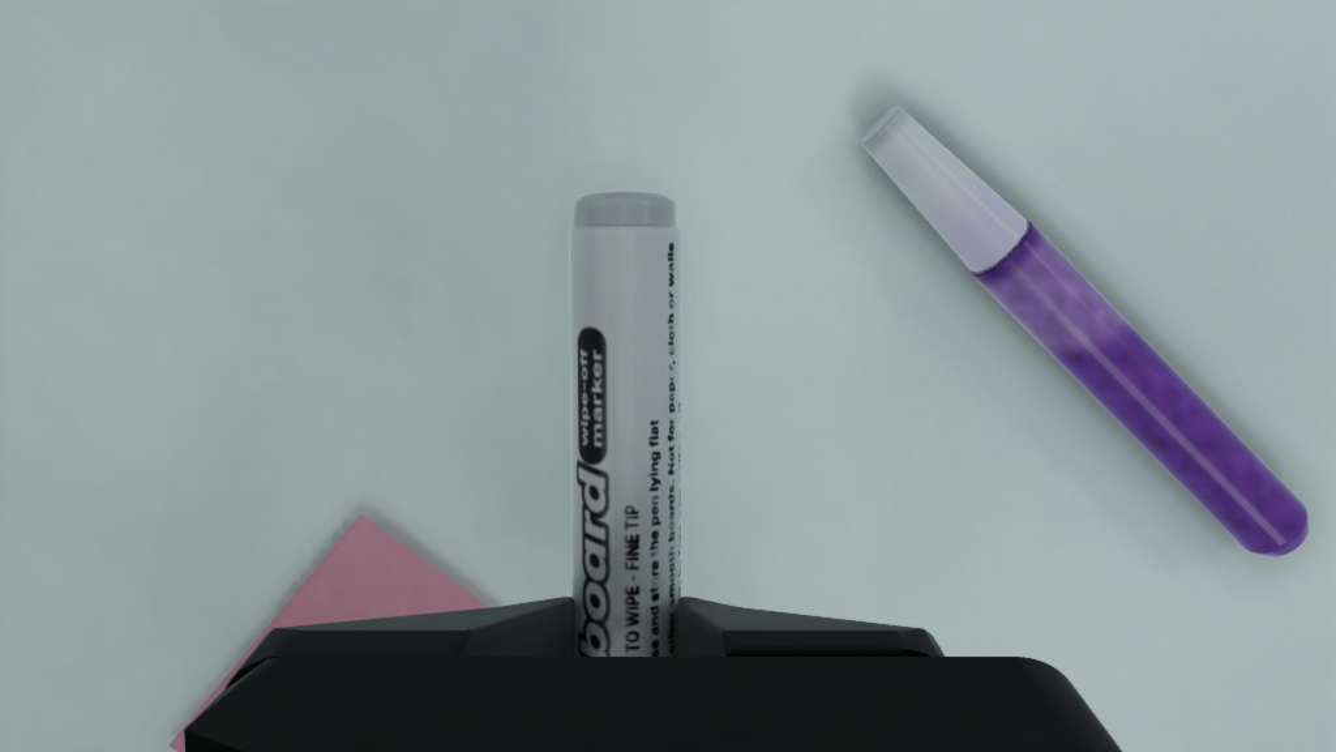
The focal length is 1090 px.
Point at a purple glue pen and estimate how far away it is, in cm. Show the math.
Position in the image: (1129, 384)
Opposite edges: (1120, 424), (1174, 370)
Span in the image = √((1174 − 1120)² + (424 − 370)²) = 76 px
Real span ≈ 1.5 cm
Distance from the camera = focal length × real span / span in the image = 1090 × 1.5 / 76 = 21.5 cm
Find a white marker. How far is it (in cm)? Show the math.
Position in the image: (645, 559)
Opposite edges: (570, 424), (680, 424)
Span in the image = 680 − 570 = 110 px
Real span ≈ 1.6 cm
Distance from the camera = focal length × real span / span in the image = 1090 × 1.6 / 110 = 15.9 cm
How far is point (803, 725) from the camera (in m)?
0.083
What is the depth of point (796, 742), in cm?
8.1
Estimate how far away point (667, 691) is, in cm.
8.6
